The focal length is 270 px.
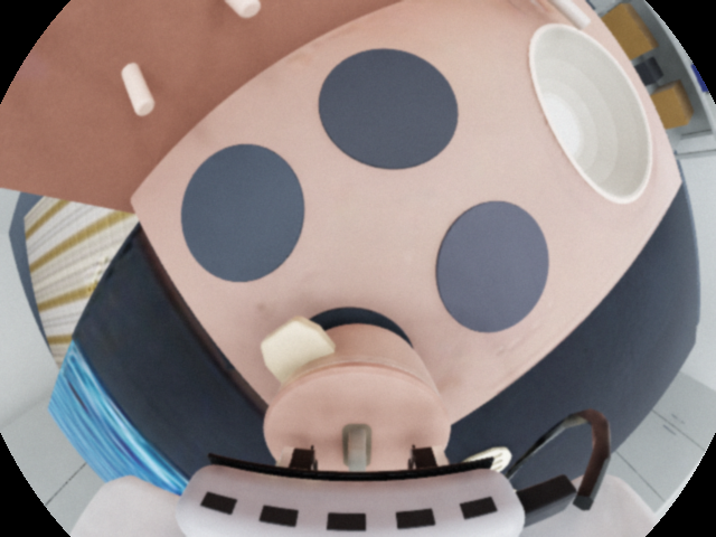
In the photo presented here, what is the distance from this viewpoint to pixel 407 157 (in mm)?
169

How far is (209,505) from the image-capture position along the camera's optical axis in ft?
0.112

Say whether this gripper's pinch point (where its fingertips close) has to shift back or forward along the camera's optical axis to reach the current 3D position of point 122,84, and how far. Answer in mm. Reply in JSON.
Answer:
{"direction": "back", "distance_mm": 23}

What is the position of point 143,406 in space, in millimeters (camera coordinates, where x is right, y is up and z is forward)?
(-288, -186, 250)

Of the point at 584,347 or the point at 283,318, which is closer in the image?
the point at 283,318

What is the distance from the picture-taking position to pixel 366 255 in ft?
0.601

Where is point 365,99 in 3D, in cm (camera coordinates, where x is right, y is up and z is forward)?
(0.5, 11.7, 16.2)

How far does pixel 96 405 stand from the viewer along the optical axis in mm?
258

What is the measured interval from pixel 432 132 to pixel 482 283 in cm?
11.3

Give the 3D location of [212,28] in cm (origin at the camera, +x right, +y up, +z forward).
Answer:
(-8.3, 13.6, 9.4)

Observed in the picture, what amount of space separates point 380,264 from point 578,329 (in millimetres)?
253

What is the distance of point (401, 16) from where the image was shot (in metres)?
0.153

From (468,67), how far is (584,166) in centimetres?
21.1

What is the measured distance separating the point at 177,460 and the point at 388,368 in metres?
0.398

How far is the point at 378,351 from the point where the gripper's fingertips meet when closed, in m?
0.054

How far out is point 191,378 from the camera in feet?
0.788

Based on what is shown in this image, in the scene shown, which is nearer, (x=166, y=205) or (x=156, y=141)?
(x=156, y=141)

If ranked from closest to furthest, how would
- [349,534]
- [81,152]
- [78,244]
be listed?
[349,534], [81,152], [78,244]

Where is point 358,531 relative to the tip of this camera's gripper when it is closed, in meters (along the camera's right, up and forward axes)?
(-0.002, 0.041, -0.073)

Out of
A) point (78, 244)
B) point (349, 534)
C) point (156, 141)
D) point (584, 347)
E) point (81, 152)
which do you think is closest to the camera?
point (349, 534)

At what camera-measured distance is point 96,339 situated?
0.236 m

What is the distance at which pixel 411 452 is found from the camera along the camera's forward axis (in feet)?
0.334

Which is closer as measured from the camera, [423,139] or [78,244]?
[423,139]

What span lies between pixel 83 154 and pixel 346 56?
19.7 centimetres

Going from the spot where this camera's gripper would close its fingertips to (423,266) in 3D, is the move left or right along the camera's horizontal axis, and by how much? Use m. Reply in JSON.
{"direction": "right", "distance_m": 0.043}

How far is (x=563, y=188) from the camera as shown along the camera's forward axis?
17.4cm

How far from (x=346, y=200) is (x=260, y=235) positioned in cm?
6.3
